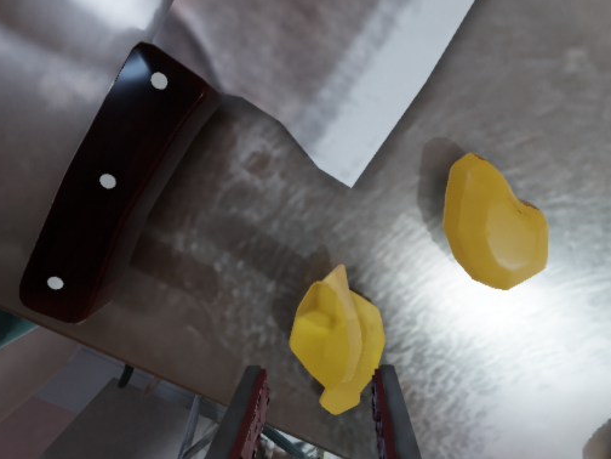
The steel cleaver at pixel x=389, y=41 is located 0.13 meters from the end effector's fingertips.
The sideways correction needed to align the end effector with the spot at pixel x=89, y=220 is 0.08 meters left.
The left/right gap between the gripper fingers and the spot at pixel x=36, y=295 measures 0.11 meters left.
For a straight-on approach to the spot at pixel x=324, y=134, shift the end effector 0.00 meters right and 0.09 meters up.
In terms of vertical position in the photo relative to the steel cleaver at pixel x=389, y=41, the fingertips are further down.
